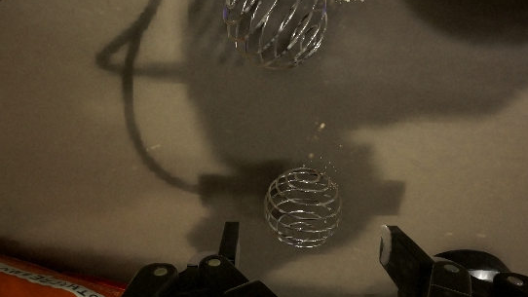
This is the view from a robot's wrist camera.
Operator: Could you tell me how far to the left or right the surface at <503, 118> is from the fingers?
(A) 14 cm to the left
(B) 14 cm to the right
Robot: (B) 14 cm to the right
Operator: How should I move — left/right, up/down — so the gripper aims at the surface at <522, 39>?
(A) 13 cm to the left and 11 cm down
(B) 13 cm to the right and 11 cm up
(C) 13 cm to the right and 11 cm down
(D) 13 cm to the left and 11 cm up
Robot: (B) 13 cm to the right and 11 cm up
Operator: Would the surface at <24, 214> remain out ahead of the end effector after it moves 5.1 cm forward?
(A) No
(B) Yes
Robot: (B) Yes
Operator: Check: the surface at <24, 214> lies to the left of the end effector?
(A) Yes
(B) No
Robot: (A) Yes
Operator: Give me the depth of the surface at <503, 118>.
(A) 13 cm
(B) 20 cm
(C) 8 cm
Robot: (B) 20 cm
